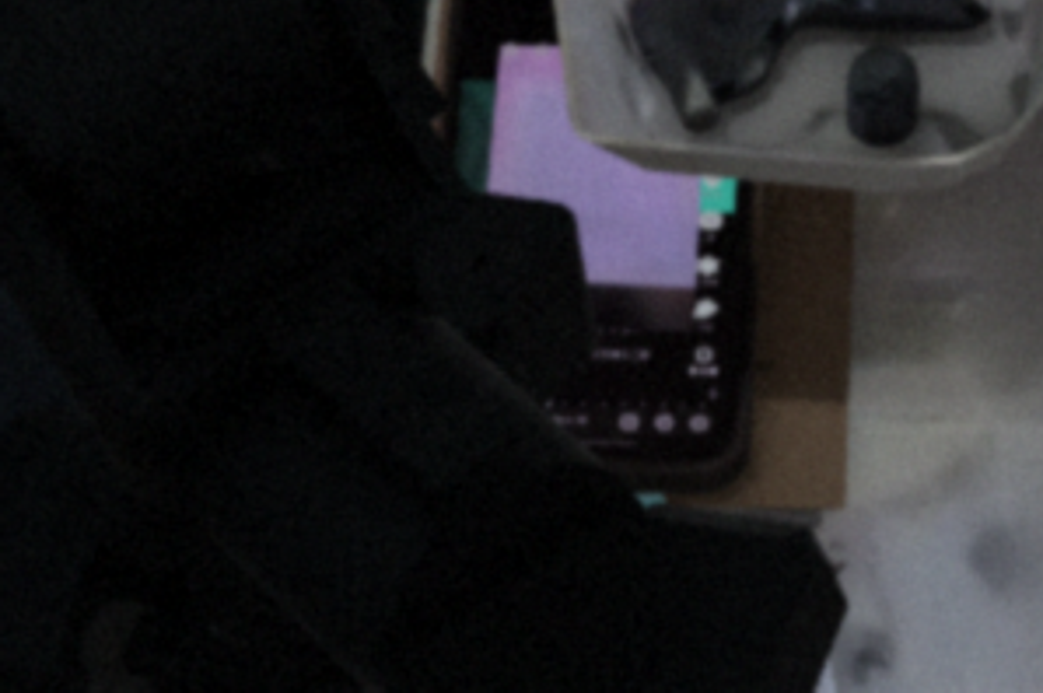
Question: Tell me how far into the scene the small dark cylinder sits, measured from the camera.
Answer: Approximately 1.24 m.

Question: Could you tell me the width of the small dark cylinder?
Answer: Approximately 0.02 m.

